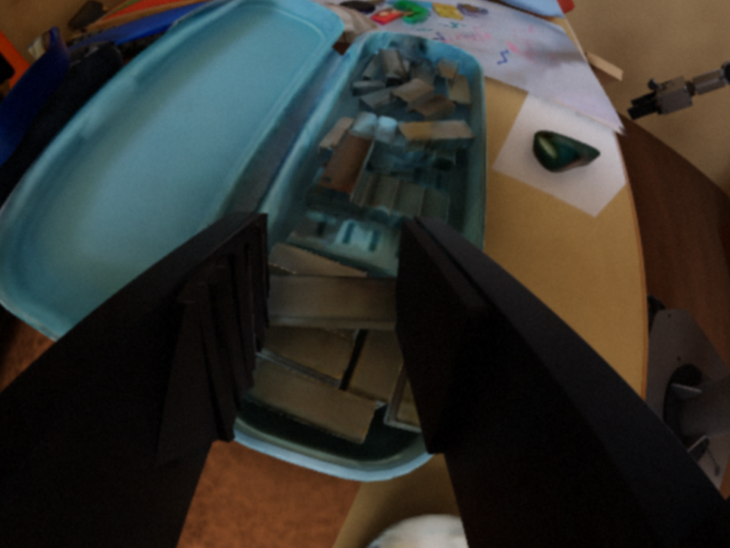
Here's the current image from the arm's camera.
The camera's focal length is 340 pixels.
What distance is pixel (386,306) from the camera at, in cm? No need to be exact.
around 9 cm
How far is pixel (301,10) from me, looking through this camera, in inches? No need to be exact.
around 7 in
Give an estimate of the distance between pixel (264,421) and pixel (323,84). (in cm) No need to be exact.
around 14 cm
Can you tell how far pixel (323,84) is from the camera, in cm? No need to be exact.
around 14 cm
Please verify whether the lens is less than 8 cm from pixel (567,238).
nope
